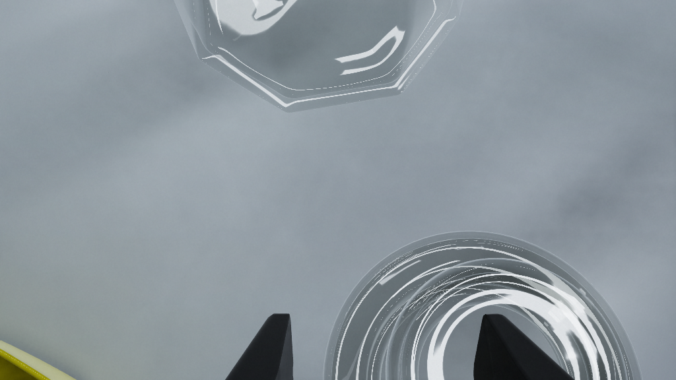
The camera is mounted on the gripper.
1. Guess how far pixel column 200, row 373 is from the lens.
197 mm
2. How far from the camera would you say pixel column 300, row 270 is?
210 mm
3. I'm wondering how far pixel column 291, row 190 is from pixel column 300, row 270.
32 mm
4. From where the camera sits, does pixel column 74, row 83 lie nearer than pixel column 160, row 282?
no
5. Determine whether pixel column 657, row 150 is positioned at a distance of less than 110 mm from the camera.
no
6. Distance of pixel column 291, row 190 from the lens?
223 mm
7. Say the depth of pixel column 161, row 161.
229 mm
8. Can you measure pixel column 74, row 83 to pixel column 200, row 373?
135 mm
